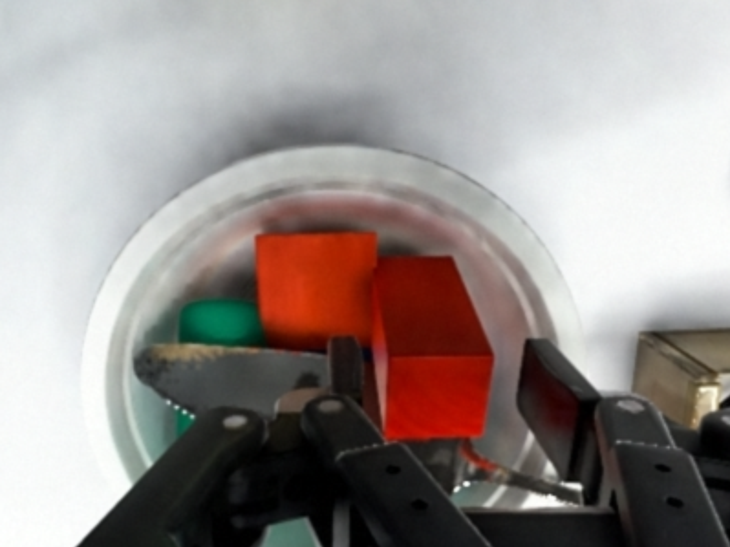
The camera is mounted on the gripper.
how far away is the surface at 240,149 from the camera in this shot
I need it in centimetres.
22.7

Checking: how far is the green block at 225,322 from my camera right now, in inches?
7.8

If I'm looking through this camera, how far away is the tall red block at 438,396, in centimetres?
16.7

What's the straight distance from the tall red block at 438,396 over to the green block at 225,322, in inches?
2.9

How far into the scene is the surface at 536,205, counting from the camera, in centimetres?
23.7

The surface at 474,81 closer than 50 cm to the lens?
Yep.

